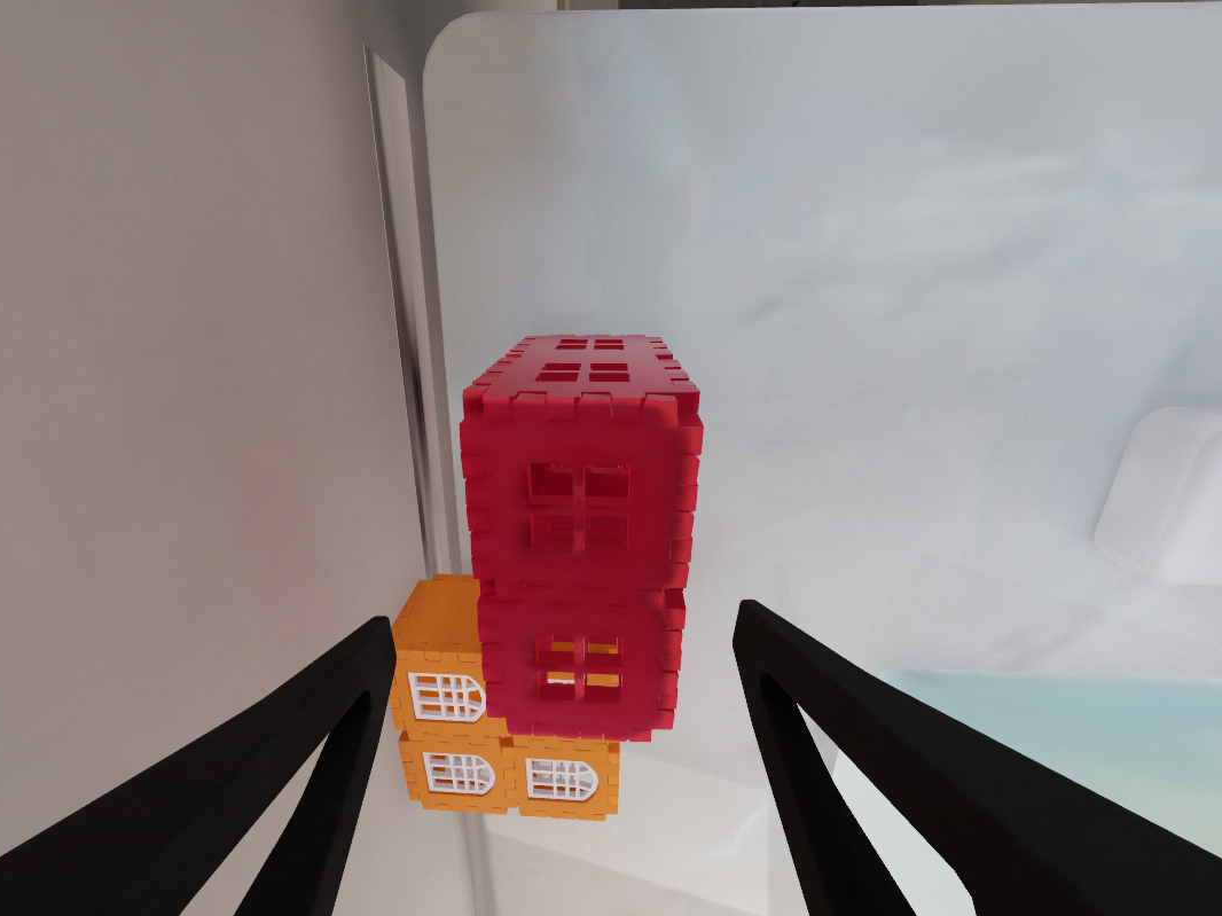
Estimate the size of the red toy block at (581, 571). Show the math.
Real span: about 12.7 cm
Edge pixels: (581, 336), (581, 738)
Apparent span = 738 - 336 = 402 px
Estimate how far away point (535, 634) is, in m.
0.127
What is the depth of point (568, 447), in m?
0.105
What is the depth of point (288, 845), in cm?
8.1
